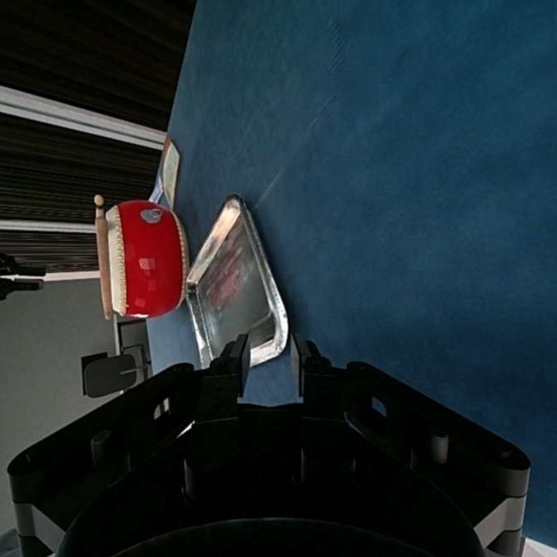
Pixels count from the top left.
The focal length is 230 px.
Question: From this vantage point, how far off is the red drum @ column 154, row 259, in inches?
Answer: ~14.9in

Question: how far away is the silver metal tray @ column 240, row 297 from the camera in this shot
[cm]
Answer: ~28.3cm

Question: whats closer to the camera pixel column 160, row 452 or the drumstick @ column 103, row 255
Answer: Pixel column 160, row 452

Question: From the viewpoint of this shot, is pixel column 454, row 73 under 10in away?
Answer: Yes

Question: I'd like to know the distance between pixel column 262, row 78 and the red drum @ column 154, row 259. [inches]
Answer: ~11.5in

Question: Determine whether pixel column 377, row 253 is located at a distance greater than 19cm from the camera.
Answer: No

